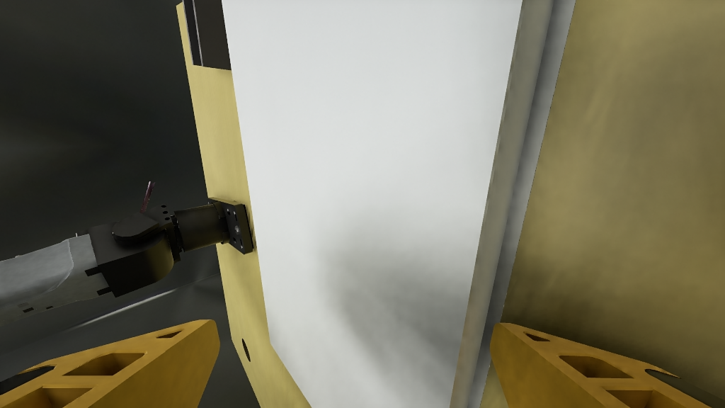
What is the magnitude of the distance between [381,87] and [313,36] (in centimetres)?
4.1

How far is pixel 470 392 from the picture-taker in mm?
115

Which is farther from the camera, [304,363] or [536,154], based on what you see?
[304,363]

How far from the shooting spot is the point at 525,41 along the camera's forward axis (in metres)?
0.061

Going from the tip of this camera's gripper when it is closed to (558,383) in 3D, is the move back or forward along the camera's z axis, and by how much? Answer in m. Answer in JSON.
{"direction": "back", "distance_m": 0.029}

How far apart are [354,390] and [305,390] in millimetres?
82

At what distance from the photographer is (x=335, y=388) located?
0.141 metres

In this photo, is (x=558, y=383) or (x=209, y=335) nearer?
(x=558, y=383)

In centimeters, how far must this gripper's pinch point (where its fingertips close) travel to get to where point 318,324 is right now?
6.4

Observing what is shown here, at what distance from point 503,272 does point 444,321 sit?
0.117 ft

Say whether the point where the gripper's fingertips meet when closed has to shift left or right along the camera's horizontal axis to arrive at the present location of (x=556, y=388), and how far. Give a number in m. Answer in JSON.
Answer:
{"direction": "right", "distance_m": 0.048}

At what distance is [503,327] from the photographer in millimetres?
80

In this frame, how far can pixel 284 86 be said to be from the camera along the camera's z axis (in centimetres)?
11.2

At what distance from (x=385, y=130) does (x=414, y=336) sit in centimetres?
7.0

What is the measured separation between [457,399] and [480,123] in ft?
0.365

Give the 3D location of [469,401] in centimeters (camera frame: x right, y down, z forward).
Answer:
(5.1, 9.4, 11.7)

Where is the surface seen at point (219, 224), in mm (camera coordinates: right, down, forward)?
(-213, 30, 364)

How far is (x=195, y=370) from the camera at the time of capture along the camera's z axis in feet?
0.242

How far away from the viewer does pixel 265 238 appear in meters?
0.178

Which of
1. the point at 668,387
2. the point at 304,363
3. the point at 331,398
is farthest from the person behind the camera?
the point at 304,363

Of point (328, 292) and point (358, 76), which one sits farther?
point (328, 292)

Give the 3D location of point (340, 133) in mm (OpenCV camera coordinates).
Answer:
(-8, -26, 90)

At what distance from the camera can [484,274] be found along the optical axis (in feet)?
0.281

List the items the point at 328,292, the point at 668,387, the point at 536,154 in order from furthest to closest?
the point at 328,292 → the point at 536,154 → the point at 668,387

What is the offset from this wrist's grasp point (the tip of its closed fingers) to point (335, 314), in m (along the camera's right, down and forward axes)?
(-0.011, 0.011, 0.036)

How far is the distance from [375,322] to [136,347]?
74mm

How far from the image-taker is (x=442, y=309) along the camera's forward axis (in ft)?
0.239
